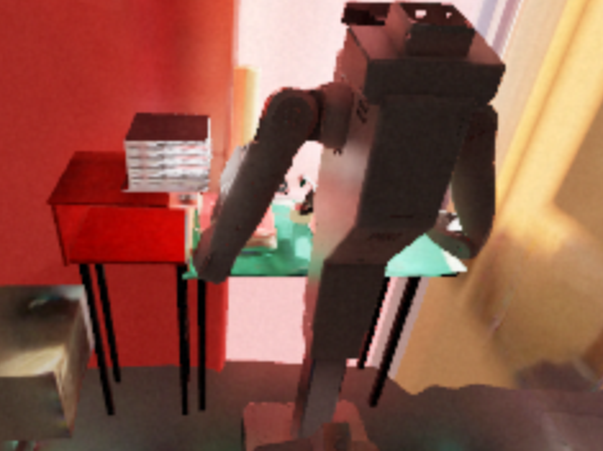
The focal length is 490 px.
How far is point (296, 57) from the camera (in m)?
1.717
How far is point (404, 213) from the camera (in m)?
1.044
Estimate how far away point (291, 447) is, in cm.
171.3
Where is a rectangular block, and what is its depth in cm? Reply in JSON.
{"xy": [150, 129], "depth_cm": 148.2}
